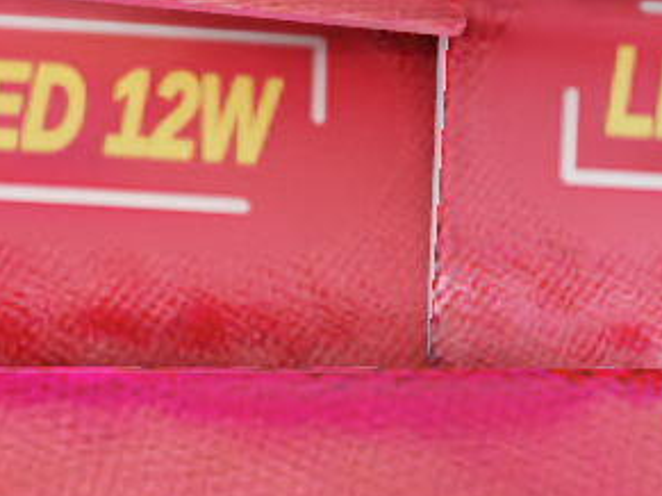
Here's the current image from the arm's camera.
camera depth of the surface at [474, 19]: 5.6 inches
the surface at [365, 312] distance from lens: 5.4 inches
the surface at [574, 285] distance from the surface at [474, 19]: 1.0 inches
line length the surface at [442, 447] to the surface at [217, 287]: 1.2 inches
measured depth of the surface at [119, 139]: 5.5 inches
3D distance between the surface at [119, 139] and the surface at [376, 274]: 0.9 inches
